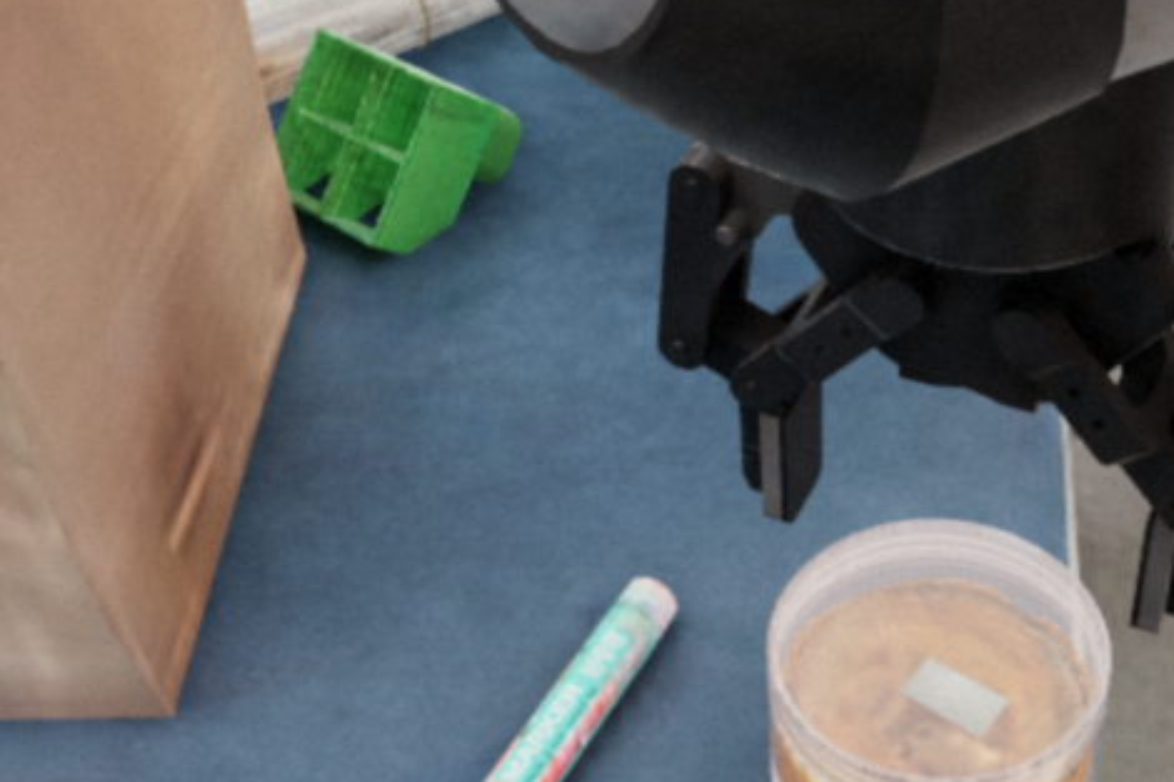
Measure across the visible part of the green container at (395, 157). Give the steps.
True size ≈ 7.2 cm
Edge pixels: (287, 107), (466, 190)
Size in the image = √((466 - 287)² + (190 - 107)²) = 197 px
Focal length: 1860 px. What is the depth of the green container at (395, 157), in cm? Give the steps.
Distance = focal length · true size / size in the image = 1860 · 7.2 / 197 = 68.0 cm
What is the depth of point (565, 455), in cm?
59.4
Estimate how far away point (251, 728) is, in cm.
51.7
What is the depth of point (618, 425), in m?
0.60
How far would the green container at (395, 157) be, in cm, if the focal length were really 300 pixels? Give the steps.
Distance = focal length · true size / size in the image = 300 · 7.2 / 197 = 11.0 cm
